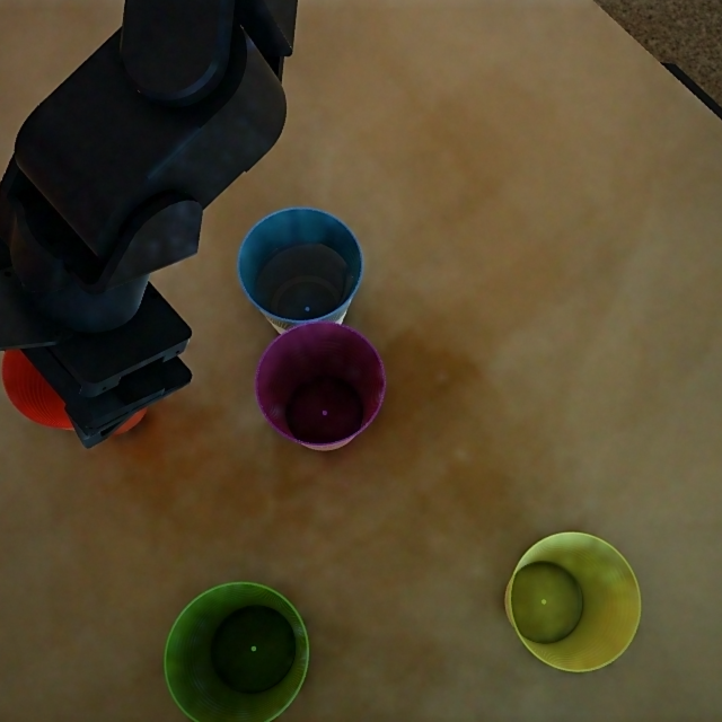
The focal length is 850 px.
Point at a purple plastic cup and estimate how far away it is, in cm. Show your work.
Pixel: (320, 361)
Opposite edges: (275, 428), (365, 338)
Apparent size = sqrt((365 - 275)^2 + (428 - 338)^2) = 127 px
Actual size ≈ 7.9 cm
Distance = focal length * actual size / apparent size = 850 * 7.9 / 127 = 52.9 cm
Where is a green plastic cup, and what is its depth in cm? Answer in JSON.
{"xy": [243, 665], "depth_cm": 52.8}
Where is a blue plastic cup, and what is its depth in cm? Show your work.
Pixel: (289, 255)
Opposite edges: (239, 278), (361, 257)
Apparent size = sqrt((361 - 239)^2 + (278 - 257)^2) = 124 px
Actual size ≈ 7.7 cm
Distance = focal length * actual size / apparent size = 850 * 7.7 / 124 = 52.8 cm
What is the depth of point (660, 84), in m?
0.68
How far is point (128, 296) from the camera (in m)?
0.41
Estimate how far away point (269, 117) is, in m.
0.38
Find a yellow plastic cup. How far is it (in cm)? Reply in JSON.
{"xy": [587, 581], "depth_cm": 54.7}
